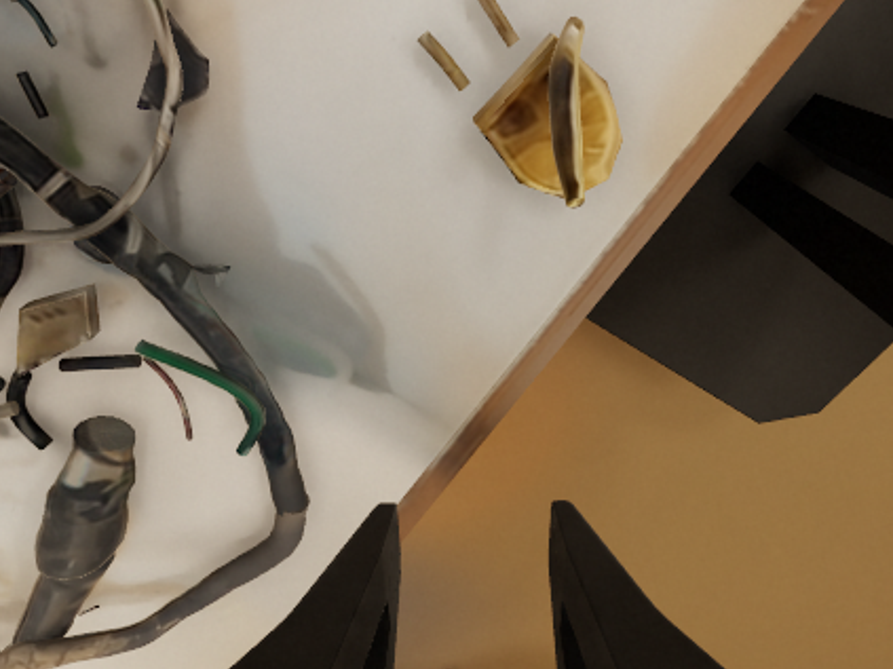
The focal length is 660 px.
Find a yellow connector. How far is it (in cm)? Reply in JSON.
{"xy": [528, 129], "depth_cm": 18.4}
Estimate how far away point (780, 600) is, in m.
1.501
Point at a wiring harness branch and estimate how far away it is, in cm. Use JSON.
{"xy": [195, 319], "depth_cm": 20.4}
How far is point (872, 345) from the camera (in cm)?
90.7
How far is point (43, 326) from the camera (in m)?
0.208
